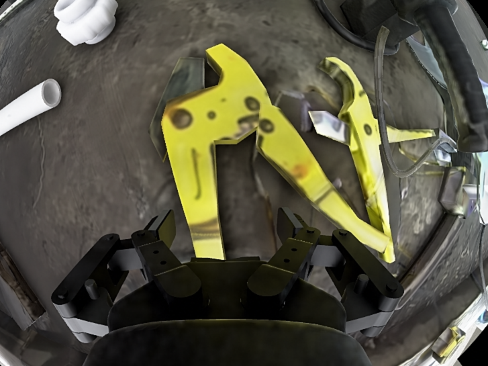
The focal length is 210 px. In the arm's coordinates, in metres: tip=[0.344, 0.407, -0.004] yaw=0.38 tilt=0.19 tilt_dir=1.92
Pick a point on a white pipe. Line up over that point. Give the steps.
White pipe: pixel (27, 105)
Going straight down, the gripper lands at: (225, 215)
Gap right in the picture ≈ -0.207 m
Gap up in the picture ≈ 0.114 m
Picture right, in the arm's axes = (cos(yaw), sin(yaw)) = (cos(0.38), sin(0.38)) = (0.929, 0.371)
Picture up, in the arm's axes = (-sin(yaw), cos(yaw)) = (-0.371, 0.929)
Move = gap right × picture right + gap up × picture up = -0.207 × (0.929, 0.371) + 0.114 × (-0.371, 0.929) = (-0.235, 0.029) m
Goal = tip + move = (0.344, 0.407) + (-0.235, 0.029) = (0.109, 0.436) m
Length of the move = √((-0.235)² + 0.029²) = 0.237 m
Already lined up (within 0.02 m)? 0.237 ≥ 0.02, so no
